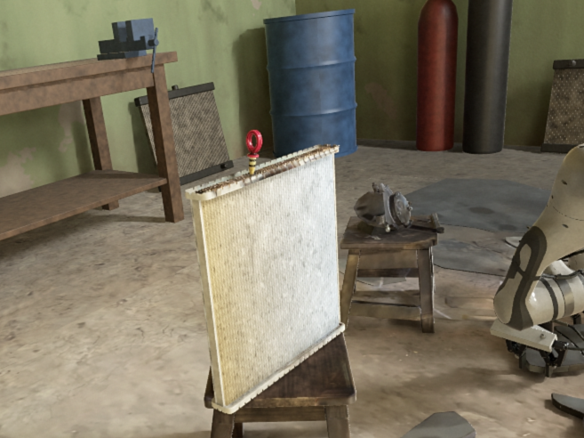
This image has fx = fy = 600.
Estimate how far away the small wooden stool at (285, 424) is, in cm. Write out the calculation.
True span ≈ 24.6 cm
Opposite edges: (211, 424), (349, 424)
Apparent span = 349 - 211 = 138 px
Distance = focal length × true span / apparent span = 600 × 24.6 / 138 = 107.0 cm
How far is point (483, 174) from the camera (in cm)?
317.2
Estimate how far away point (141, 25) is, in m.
2.470
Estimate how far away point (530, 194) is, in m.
2.766
